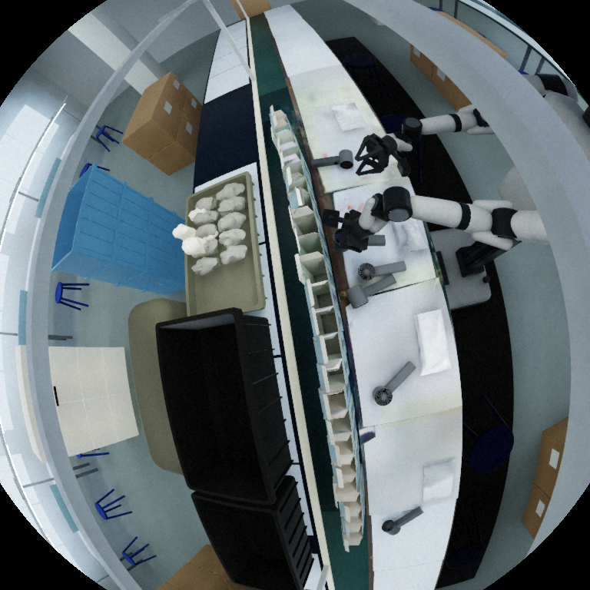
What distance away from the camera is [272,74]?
1.092 meters

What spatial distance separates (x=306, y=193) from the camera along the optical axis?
2.237 ft

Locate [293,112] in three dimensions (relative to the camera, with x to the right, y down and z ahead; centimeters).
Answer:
(-0.6, -92.4, 97.9)

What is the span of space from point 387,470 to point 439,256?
1.114m

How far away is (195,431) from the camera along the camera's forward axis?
0.725 metres

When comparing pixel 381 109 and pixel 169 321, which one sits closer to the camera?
pixel 169 321

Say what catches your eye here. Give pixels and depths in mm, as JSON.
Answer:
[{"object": "white bag", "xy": [353, 120], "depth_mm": 853}, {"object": "carton", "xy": [347, 509], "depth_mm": 459}, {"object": "grey handheld electric fan", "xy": [346, 162], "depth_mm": 799}]

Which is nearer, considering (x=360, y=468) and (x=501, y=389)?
(x=360, y=468)

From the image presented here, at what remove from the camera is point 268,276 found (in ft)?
2.840

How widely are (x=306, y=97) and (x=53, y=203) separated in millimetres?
1214

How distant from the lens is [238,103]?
1.096 metres

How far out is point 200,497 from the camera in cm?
57.5

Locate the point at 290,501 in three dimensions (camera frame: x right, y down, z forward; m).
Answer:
(-0.015, 0.732, 0.636)

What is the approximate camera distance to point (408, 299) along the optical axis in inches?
28.29

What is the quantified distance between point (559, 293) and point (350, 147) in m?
1.899

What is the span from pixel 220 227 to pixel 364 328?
0.644m

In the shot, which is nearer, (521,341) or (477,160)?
(521,341)

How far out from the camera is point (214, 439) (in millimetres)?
808
